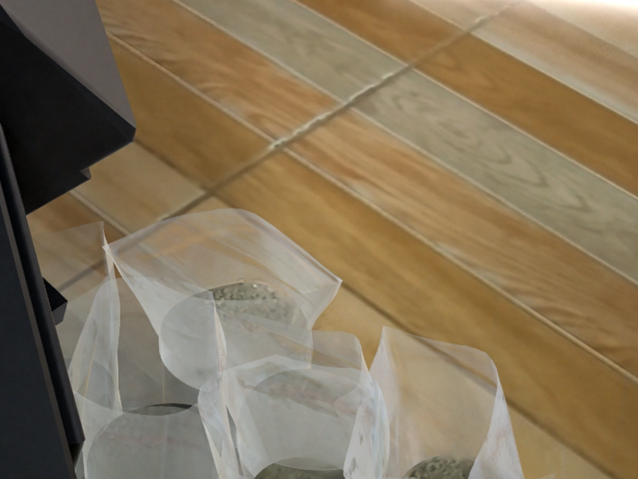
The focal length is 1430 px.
Query: Need depth of the filled translucent bag at <289, 422> from the camera. Report lengths in meters. Leave out the unit.
Result: 0.609
Query: How far does point <585, 238> lie from the point of view of this shot (meters)? Leave out the unit.
Result: 0.909
Query: Tell me which of point <595, 265> and point <325, 26> sits nearer to the lens.
Result: point <595, 265>
Query: Are the camera and point <192, 184> less than 2 m apart? (yes/no)
Result: yes
Query: For this image, determine the depth of point <298, 63>. Report lengths in meters. Leave out the unit.
Result: 1.040
Query: Tell me the distance from the camera to point <32, 213>. Report lengths in meters. Leave out the unit.
Result: 0.919
Query: Checking: how far is point <633, 77> from my camera right now (meters)? Leave out the unit.
Result: 1.033
